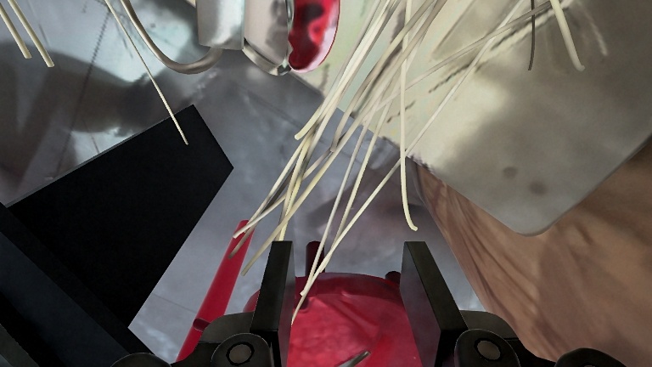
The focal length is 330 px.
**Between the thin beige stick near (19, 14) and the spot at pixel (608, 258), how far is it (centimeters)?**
About 33.7 cm

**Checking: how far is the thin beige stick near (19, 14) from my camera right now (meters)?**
About 0.129 m

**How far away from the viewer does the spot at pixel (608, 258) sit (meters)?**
About 0.214 m

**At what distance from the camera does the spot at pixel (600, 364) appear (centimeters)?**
About 6.4 cm

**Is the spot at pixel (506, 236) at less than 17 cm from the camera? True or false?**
False

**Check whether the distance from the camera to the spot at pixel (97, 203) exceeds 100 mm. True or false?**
True

